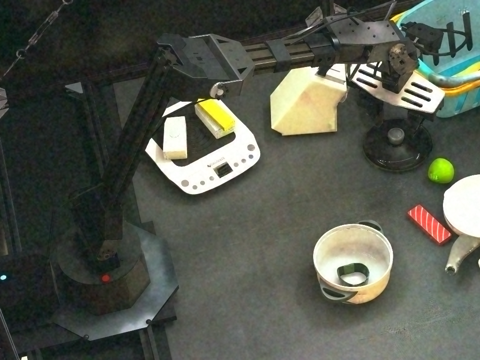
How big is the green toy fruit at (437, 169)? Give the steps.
Actual span ≈ 3.9 cm
Opposite edges: (429, 167), (453, 174)
Apparent span = √((453 - 429)² + (174 - 167)²) = 25 px
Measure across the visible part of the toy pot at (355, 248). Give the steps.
Actual span ≈ 12.3 cm
Opposite edges: (344, 225), (365, 302)
Apparent span = √((365 - 344)² + (302 - 225)²) = 80 px
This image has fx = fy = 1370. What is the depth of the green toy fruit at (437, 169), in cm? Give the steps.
Depth = focal length × actual span / apparent span = 1370 × 3.9 / 25 = 213.7 cm
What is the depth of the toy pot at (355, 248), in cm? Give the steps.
Depth = focal length × actual span / apparent span = 1370 × 12.3 / 80 = 210.6 cm
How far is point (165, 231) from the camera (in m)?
2.13
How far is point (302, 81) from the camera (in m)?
2.16
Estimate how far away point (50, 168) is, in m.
2.23
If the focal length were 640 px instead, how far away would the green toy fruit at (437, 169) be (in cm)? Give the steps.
Depth = focal length × actual span / apparent span = 640 × 3.9 / 25 = 99.8 cm
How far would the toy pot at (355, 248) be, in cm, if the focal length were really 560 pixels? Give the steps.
Depth = focal length × actual span / apparent span = 560 × 12.3 / 80 = 86.1 cm
